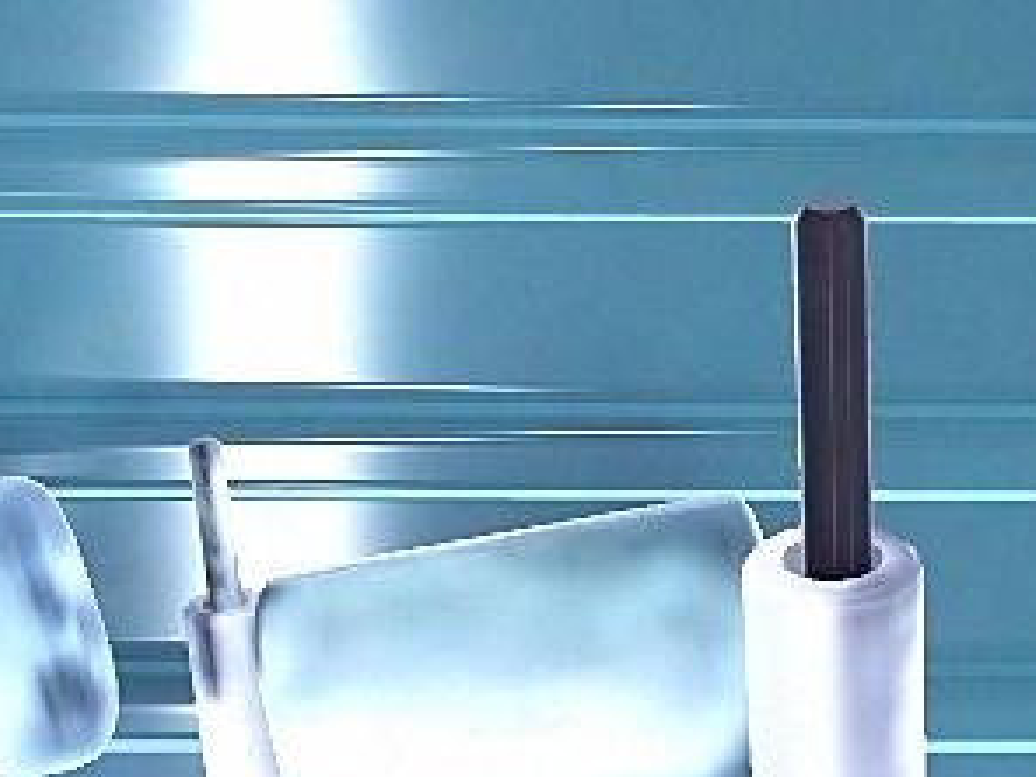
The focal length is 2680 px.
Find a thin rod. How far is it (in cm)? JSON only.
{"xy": [834, 257], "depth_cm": 8.1}
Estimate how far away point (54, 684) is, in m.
0.175
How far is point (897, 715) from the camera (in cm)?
8.8
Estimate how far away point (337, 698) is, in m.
0.176
